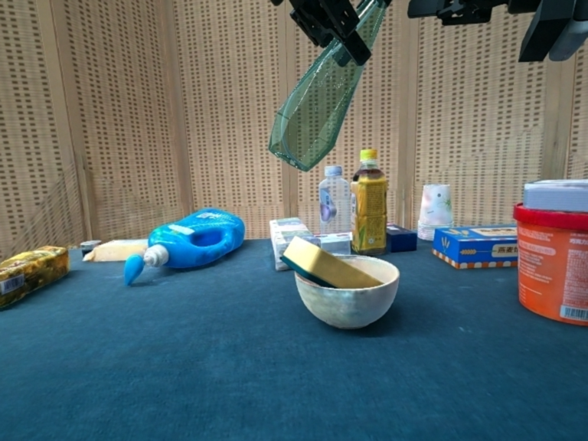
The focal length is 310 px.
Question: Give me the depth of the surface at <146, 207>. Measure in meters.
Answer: I'd estimate 1.233 m.

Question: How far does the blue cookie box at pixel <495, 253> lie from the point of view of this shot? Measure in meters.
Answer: Its depth is about 0.490 m.

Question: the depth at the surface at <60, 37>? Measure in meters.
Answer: Maybe 0.924 m.

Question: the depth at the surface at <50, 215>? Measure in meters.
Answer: Estimated at 0.973 m.

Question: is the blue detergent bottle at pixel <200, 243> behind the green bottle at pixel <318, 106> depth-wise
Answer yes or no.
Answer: Yes

